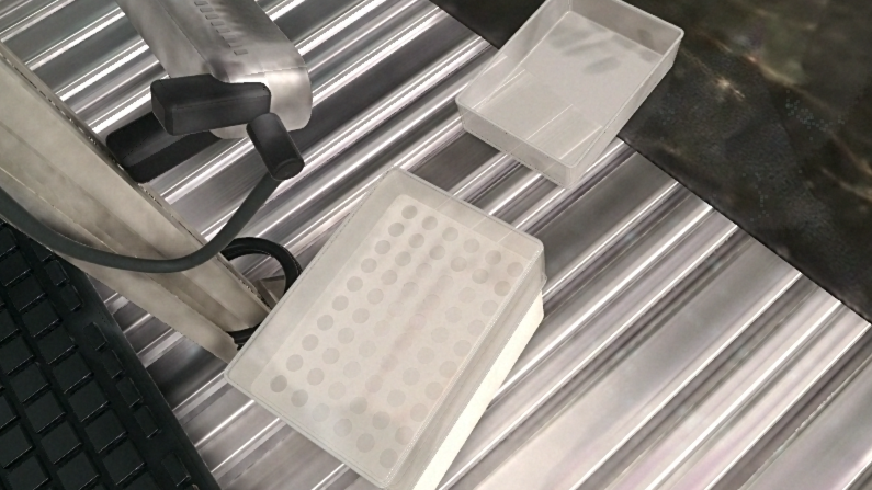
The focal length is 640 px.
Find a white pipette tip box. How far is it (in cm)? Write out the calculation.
Position in the image: (373, 389)
Edges: (318, 445), (483, 210)
Apparent size = sqrt((483 - 318)^2 + (445 - 210)^2) = 287 px
Physical size: about 11.2 cm
Distance from the camera = focal length * physical size / apparent size = 640 * 11.2 / 287 = 25.0 cm
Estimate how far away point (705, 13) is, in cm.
40.5
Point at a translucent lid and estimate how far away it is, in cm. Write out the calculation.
Position in the image: (616, 55)
Edges: (515, 32), (626, 122)
Apparent size = sqrt((626 - 515)^2 + (122 - 32)^2) = 143 px
Physical size: about 8.6 cm
Distance from the camera = focal length * physical size / apparent size = 640 * 8.6 / 143 = 38.5 cm
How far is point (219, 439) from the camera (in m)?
0.317
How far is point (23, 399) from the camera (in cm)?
30.9
